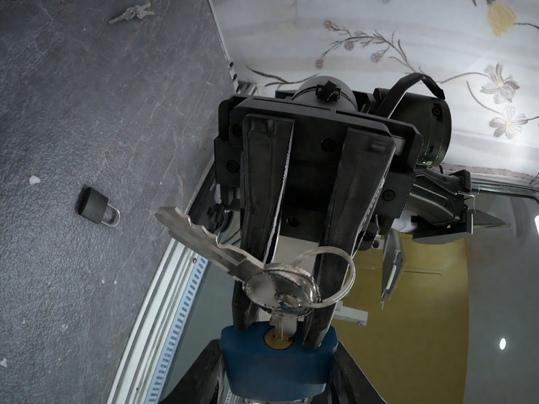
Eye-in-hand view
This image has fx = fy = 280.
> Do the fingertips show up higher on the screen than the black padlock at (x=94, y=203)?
No.
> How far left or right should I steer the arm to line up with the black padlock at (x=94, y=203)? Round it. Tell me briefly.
About 8 inches to the left, I think.
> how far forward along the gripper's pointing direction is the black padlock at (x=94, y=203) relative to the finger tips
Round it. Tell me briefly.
The black padlock at (x=94, y=203): 6 inches.
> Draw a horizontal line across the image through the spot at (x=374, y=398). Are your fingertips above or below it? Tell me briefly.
The fingertips appear above the spot at (x=374, y=398) in the image.
